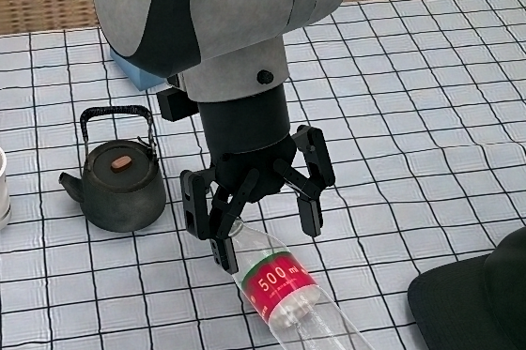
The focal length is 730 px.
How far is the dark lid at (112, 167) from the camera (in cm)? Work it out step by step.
Actual size ~ 6.0 cm
Endpoints: (93, 167), (149, 167)
Size in pixels = 149 - 93 = 56 px
Depth = focal length * actual size / size in pixels = 730 * 6.0 / 56 = 78.2 cm
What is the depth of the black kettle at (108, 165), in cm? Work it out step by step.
Actual size ~ 14.0 cm
Endpoints: (98, 106), (120, 232)
Size in pixels = sqrt((120 - 98)**2 + (232 - 106)**2) = 128 px
Depth = focal length * actual size / size in pixels = 730 * 14.0 / 128 = 79.8 cm
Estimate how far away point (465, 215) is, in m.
0.808
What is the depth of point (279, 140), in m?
0.613
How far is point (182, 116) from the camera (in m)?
0.667
